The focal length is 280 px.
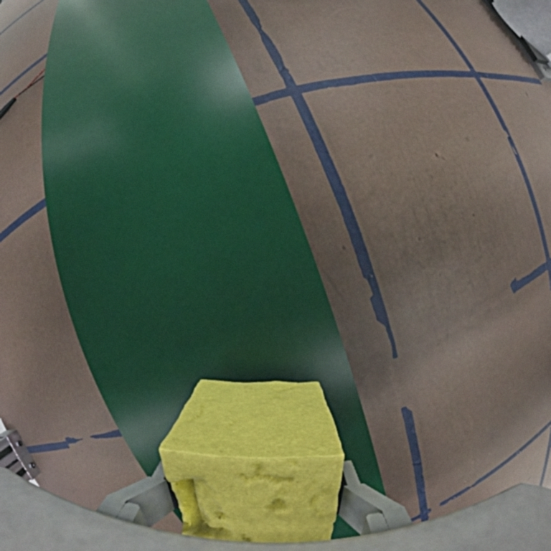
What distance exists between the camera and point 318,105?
8.47 inches

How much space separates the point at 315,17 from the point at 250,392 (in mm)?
350

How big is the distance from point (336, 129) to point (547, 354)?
1.197ft

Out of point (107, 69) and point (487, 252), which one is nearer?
point (107, 69)

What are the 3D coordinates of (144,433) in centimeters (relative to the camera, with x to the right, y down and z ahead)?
(-8.2, 9.9, 14.4)

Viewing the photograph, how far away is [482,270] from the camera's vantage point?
0.221 metres

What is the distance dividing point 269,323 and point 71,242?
130mm

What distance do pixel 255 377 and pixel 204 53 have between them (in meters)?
0.206

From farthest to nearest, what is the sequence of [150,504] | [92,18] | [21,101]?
[21,101] → [92,18] → [150,504]

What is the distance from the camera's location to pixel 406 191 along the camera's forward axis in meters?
0.218

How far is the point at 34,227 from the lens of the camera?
0.210 meters

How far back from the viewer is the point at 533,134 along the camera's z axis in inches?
8.72

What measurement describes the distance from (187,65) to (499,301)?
1.106 ft

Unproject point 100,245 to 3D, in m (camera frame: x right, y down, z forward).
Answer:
(-0.103, -0.017, 0.143)

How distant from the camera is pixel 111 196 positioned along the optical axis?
14.3 cm

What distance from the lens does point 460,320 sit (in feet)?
0.724

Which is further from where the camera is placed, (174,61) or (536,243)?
(536,243)

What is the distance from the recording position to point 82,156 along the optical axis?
0.142 meters

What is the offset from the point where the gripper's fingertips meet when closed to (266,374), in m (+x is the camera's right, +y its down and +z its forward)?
(0.003, -0.030, 0.046)

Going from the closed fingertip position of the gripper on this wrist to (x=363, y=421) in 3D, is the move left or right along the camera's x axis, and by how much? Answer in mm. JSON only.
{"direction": "right", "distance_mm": 60}

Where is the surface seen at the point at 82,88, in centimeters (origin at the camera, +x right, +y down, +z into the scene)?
(-14.2, -13.7, 14.1)

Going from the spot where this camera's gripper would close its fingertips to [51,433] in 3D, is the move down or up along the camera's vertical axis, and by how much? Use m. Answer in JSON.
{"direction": "down", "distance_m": 0.096}

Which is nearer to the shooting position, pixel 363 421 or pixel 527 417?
pixel 363 421

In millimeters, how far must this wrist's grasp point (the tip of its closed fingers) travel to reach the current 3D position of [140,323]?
99

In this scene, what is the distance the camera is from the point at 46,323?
0.212 m

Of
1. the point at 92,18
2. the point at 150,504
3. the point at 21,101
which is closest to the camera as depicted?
the point at 150,504

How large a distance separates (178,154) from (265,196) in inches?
2.24
